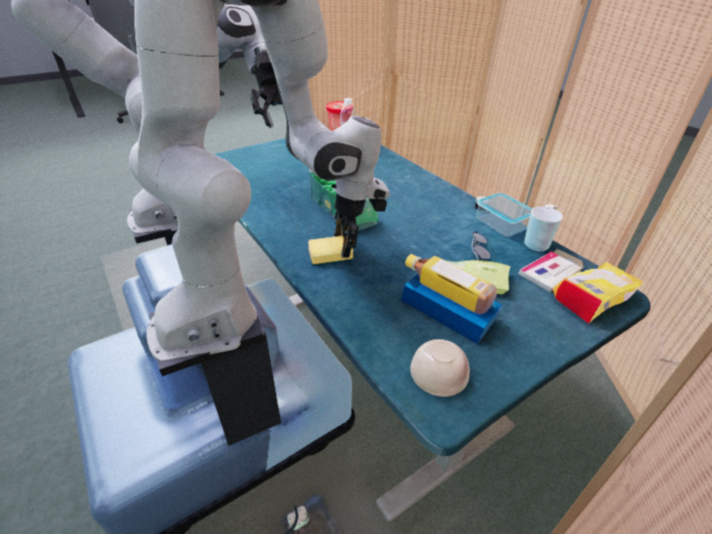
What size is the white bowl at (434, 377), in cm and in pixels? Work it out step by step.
Actual size ≈ 10.8 cm
Endpoints: (410, 368), (468, 368)
Size in pixels = 468 - 410 = 58 px
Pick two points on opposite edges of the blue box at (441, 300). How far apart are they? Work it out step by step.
Actual size ≈ 20.3 cm
Endpoints: (407, 283), (491, 325)
Size in pixels = sqrt((491 - 407)^2 + (325 - 283)^2) = 94 px
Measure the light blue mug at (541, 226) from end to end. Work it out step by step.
Actual size ≈ 12.9 cm
Endpoints: (532, 249), (551, 205)
Size in pixels = sqrt((551 - 532)^2 + (249 - 205)^2) = 48 px
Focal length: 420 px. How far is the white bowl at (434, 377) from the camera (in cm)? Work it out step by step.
Distance = focal length * actual size / size in pixels = 420 * 10.8 / 58 = 78.2 cm
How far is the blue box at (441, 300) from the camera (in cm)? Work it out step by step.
Distance = focal length * actual size / size in pixels = 420 * 20.3 / 94 = 90.7 cm
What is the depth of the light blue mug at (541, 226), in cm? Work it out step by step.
Distance = focal length * actual size / size in pixels = 420 * 12.9 / 48 = 112.9 cm
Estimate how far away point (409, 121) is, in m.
2.068
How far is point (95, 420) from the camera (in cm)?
112.1
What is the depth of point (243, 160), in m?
1.591
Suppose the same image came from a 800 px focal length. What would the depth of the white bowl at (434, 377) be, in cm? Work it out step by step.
Distance = focal length * actual size / size in pixels = 800 * 10.8 / 58 = 149.0 cm
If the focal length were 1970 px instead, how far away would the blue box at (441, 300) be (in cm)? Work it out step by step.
Distance = focal length * actual size / size in pixels = 1970 * 20.3 / 94 = 425.4 cm
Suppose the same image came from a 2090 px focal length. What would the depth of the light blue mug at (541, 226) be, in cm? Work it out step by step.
Distance = focal length * actual size / size in pixels = 2090 * 12.9 / 48 = 561.7 cm
